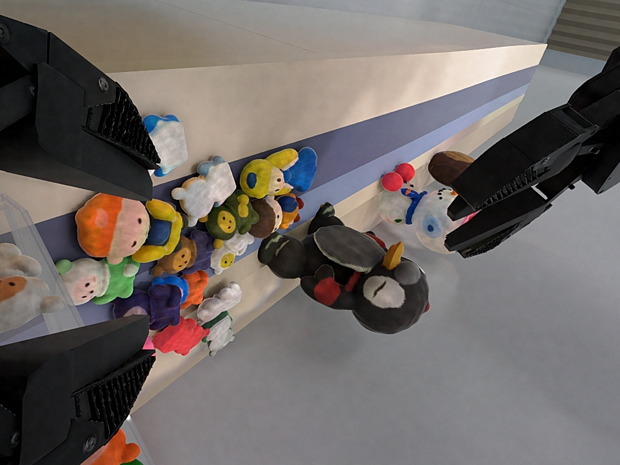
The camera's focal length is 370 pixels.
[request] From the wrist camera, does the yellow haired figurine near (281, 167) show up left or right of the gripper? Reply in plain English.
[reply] Aligning the TCP with the yellow haired figurine near (281, 167) requires a shift to the right.
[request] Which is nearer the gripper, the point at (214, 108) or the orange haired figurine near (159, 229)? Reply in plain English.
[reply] The hand is nearer to either the orange haired figurine near (159, 229) or the point at (214, 108), and that one is the orange haired figurine near (159, 229).
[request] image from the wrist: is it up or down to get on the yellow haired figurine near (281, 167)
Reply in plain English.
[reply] Pointing the TCP at the yellow haired figurine near (281, 167) means moving it in the image up.
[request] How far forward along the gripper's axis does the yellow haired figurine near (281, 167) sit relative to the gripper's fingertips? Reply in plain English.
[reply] The along-axis distance from the fingertips to the yellow haired figurine near (281, 167) works out to 0.18 meters.
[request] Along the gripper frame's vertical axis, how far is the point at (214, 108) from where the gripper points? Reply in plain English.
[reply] The up/down offset of the point at (214, 108) from the tool axis, in the gripper's own frame, is 0.12 meters up.
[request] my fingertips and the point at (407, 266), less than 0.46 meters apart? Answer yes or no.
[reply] Yes
